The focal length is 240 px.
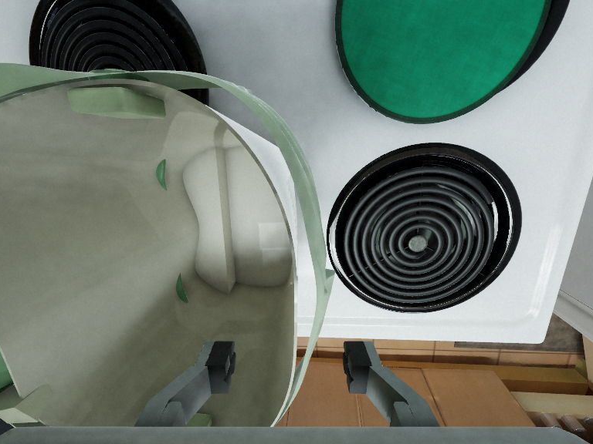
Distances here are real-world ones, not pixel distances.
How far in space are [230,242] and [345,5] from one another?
0.30 metres

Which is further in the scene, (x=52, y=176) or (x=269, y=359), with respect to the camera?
(x=269, y=359)

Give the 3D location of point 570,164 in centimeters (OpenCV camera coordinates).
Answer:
(31.5, -6.6, 27.5)

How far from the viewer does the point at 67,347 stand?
18.0 centimetres

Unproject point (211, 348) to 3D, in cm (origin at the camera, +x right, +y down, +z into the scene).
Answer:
(-4.3, 6.4, 11.9)

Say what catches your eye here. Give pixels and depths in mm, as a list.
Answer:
- heating element (415, 244): 317 mm

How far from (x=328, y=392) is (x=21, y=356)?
1444 millimetres

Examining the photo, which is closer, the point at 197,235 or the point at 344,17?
the point at 344,17

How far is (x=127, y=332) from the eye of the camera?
23.5cm

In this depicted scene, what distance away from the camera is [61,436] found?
0.242ft

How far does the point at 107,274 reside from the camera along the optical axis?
20.1cm

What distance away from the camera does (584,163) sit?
270mm

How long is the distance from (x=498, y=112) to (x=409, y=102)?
108mm

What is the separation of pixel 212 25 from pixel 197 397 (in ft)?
1.17

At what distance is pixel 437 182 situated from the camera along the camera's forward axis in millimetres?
290

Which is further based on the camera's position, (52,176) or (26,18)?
(26,18)

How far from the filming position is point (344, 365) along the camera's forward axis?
0.410ft

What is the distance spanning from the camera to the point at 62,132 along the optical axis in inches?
5.61
